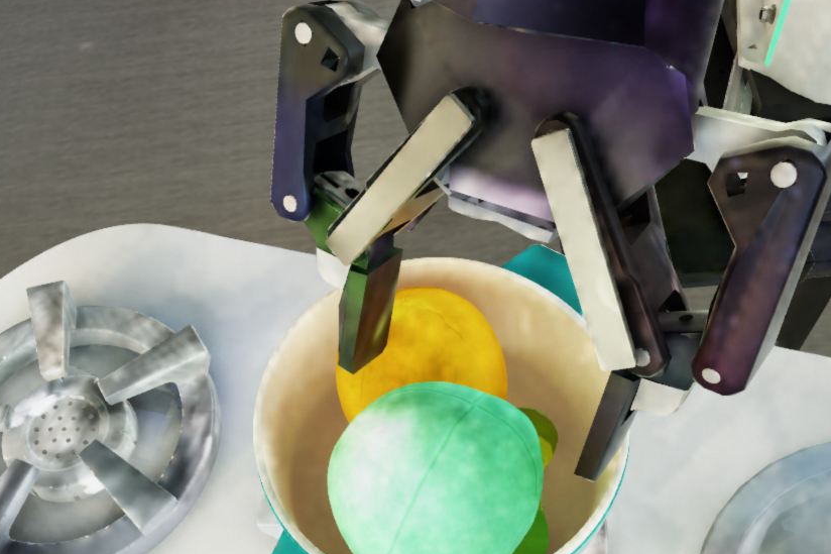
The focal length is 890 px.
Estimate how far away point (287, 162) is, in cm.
25.3
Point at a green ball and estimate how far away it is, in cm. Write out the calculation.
Pixel: (446, 478)
Edges: (327, 486), (542, 486)
Size in pixels = 542 - 327 = 215 px
Actual size ≈ 6.4 cm
Distance = focal length * actual size / size in pixels = 890 * 6.4 / 215 = 26.5 cm
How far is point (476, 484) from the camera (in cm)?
24.6
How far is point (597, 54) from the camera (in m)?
0.20
